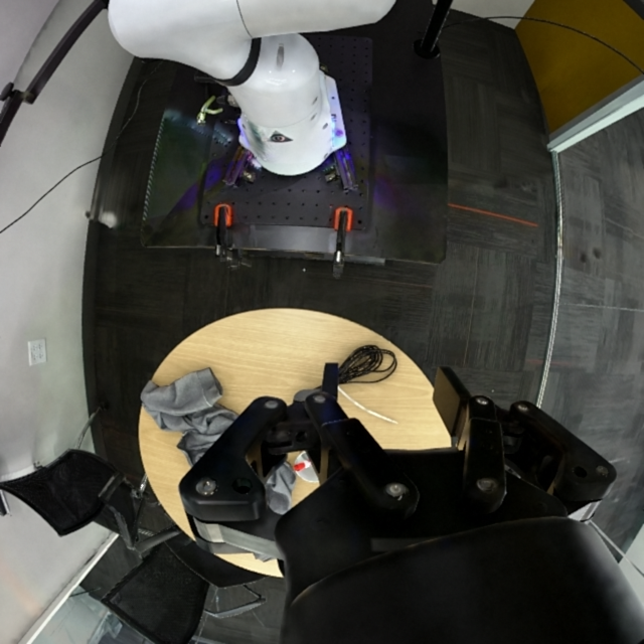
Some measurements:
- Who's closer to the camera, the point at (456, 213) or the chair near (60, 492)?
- the chair near (60, 492)
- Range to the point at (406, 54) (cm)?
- 49.1 cm
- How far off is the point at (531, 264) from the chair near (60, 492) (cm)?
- 250.2 cm
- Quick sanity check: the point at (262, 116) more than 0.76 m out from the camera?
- nope
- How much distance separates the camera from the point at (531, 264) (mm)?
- 1428 mm
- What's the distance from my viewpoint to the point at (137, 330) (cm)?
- 153.7 cm
